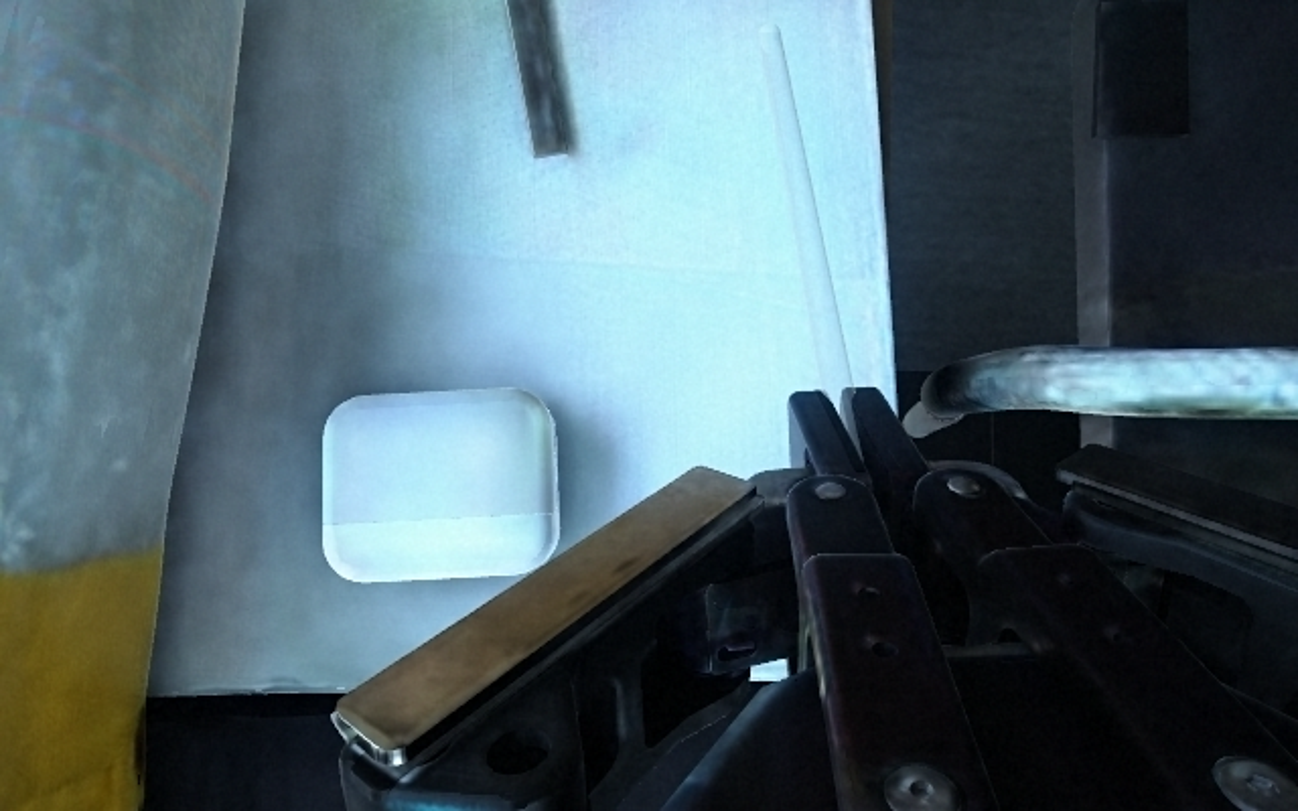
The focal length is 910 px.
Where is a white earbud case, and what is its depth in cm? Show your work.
Pixel: (455, 467)
Edge pixels: (322, 491), (557, 478)
Apparent size = √((557 - 322)² + (491 - 478)²) = 235 px
True size ≈ 5.3 cm
Depth = focal length · true size / apparent size = 910 · 5.3 / 235 = 20.5 cm
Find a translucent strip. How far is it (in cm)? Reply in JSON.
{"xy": [836, 390], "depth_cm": 15.9}
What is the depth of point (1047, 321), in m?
0.968
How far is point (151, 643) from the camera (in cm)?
21.4
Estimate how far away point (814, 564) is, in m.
0.100
